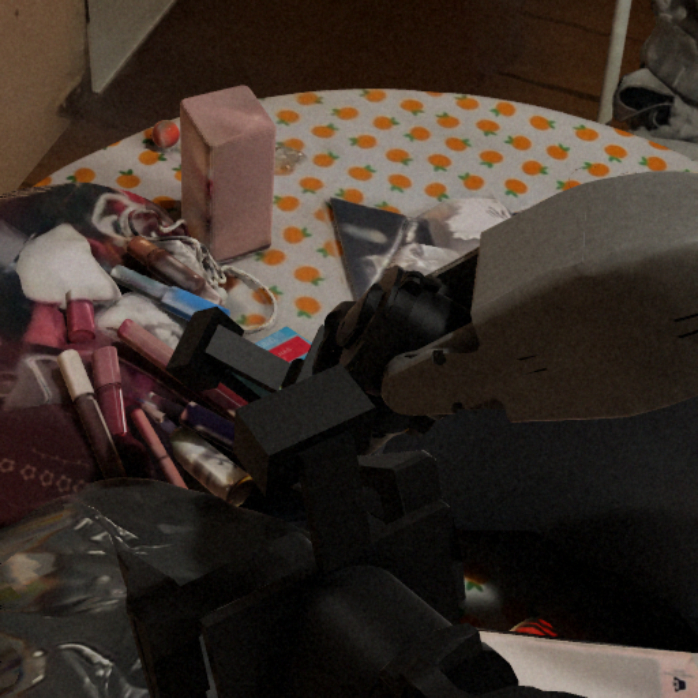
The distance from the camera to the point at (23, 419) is 897 mm.
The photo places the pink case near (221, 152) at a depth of 989 mm.
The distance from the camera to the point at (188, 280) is 978 mm.
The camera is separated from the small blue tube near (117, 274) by 979 mm.
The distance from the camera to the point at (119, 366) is 937 mm.
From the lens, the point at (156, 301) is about 973 mm away.
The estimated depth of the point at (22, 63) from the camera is 2167 mm.
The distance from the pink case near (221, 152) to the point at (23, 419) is 235 mm.
